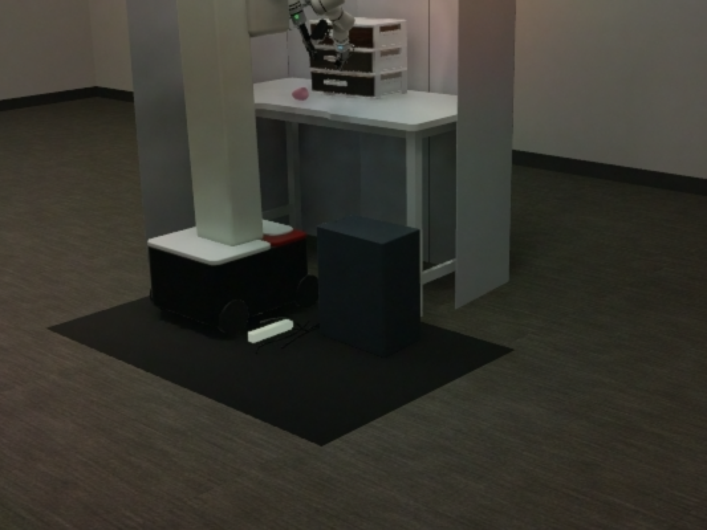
Compare the depth of the spot at pixel [163, 3] and the computer tower near [376, 321]. Which is farther?
Answer: The spot at pixel [163, 3].
Compare the depth of the spot at pixel [441, 192] and the spot at pixel [702, 361]. Which is farther?
Answer: The spot at pixel [441, 192].
Find the distance between the power strip near [257, 335] and the camera. I need it in meters.
Answer: 3.88 meters.
